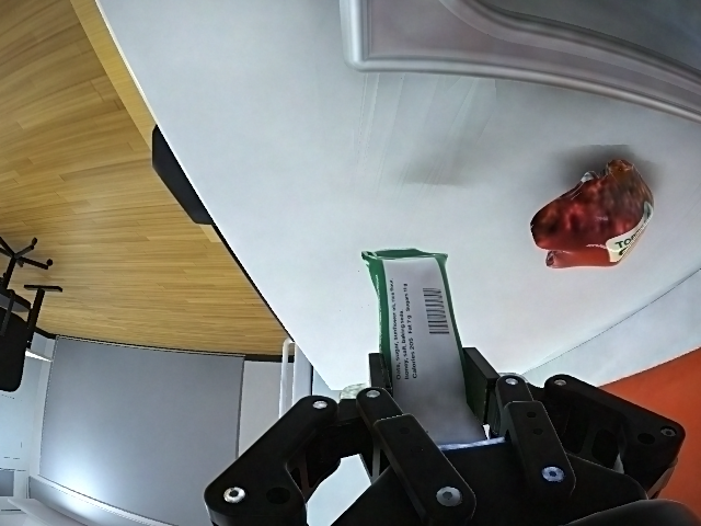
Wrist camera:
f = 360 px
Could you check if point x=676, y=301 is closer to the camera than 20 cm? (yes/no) no
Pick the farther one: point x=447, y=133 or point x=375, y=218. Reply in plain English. Point x=375, y=218 lies farther out.
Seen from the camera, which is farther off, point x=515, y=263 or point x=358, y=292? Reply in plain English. It would be point x=358, y=292.
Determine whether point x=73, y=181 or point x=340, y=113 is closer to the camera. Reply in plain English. Point x=340, y=113 is closer.
